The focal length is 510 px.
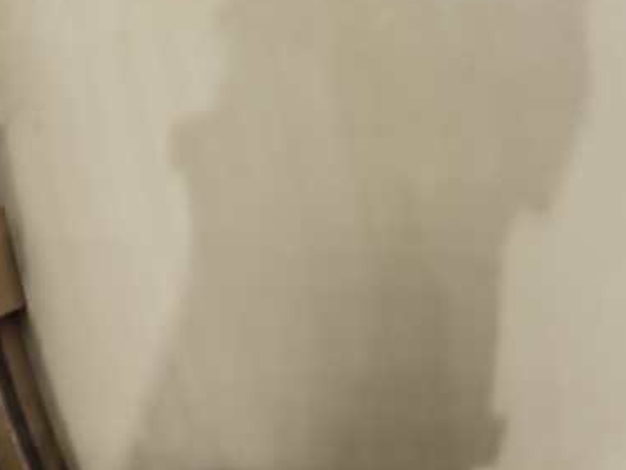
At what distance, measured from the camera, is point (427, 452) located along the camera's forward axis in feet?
0.447

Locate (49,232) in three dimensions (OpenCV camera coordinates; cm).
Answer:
(-7.4, -0.2, 12.9)

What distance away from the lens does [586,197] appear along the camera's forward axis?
0.131 m

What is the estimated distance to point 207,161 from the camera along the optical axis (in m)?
0.128

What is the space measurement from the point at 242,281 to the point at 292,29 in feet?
0.223

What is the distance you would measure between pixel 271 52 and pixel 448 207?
0.201 feet

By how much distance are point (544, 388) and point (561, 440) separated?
0.021 m

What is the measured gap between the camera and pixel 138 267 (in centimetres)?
13.0

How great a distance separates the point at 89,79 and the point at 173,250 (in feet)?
0.176

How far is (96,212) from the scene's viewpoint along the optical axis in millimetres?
129

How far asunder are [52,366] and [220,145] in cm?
8.2

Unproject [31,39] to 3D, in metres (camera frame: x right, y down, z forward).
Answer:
(-0.080, -0.060, 0.124)

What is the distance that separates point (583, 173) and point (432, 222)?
1.90 inches

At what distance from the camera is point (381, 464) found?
0.447ft

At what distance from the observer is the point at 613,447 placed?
138 mm

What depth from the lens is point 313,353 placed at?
5.24 inches

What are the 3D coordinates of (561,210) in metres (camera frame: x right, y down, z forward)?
(0.070, -0.008, 0.131)

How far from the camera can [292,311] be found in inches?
5.20
